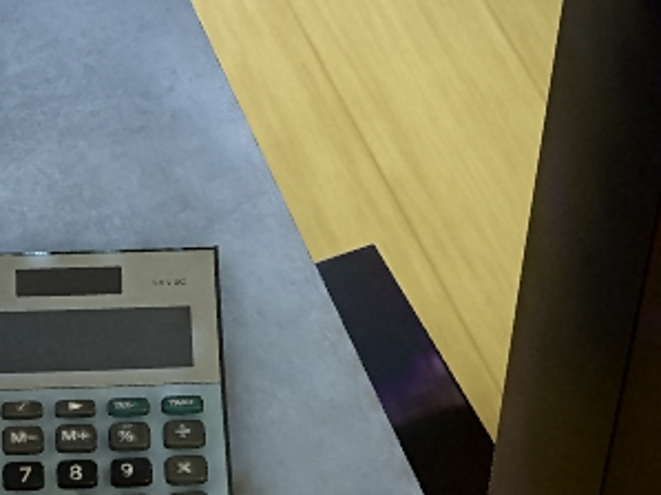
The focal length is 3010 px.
Would the grey calculator located at <135, 456> be farther from the viewpoint than pixel <604, 363>? (Y/N)
N
Estimate how far from the lens pixel <343, 91> is. Give it in metres. Round it.
2.1 metres
what is distance of pixel <476, 29> to the camera
Give it in metres. Round it.
2.2 metres
How far does pixel <414, 5> lie from the point of view of this shot in metres? Round it.
2.2 metres
Camera distance of pixel <434, 257> in metres? Round it.
2.0 metres
the depth at pixel <222, 370> in metres? Round it.
1.0 metres
distance camera pixel <69, 403>
Give it in metres. Round it.
1.0 metres
